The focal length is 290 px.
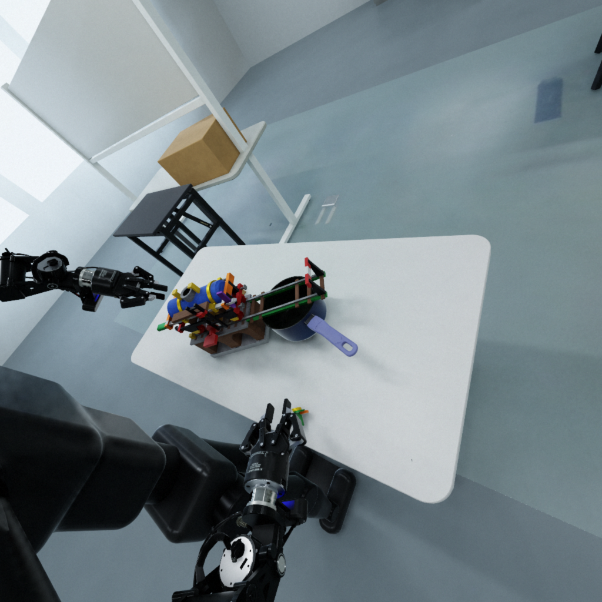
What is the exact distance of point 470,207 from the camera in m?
1.677

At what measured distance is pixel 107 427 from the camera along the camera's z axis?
1.842 ft

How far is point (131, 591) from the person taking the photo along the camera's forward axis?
144.3 cm

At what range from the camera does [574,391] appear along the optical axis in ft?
3.405

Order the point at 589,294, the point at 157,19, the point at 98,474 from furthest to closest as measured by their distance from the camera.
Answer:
the point at 157,19, the point at 589,294, the point at 98,474

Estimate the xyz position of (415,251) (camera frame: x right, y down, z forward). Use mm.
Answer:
(308, -134, 774)

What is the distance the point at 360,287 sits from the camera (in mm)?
798

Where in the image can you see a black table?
[145,218]

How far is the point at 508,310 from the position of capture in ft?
4.214

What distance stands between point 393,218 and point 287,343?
1459 millimetres

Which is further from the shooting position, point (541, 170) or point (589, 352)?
point (541, 170)

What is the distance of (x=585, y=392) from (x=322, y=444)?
3.427 feet

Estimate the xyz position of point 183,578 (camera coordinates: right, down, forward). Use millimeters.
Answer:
(-556, 1309, 1354)

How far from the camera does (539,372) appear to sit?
3.658ft

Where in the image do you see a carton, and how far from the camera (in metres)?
[210, 157], 1.766 metres

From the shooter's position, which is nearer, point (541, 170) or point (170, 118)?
point (541, 170)

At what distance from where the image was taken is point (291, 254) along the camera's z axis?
102.8 cm

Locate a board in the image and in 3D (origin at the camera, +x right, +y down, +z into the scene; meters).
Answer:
[140,66], at (-0.937, -1.369, 1.675)

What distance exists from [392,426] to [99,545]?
212.2 cm

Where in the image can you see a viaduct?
(238, 340)

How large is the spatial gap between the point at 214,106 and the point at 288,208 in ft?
2.777
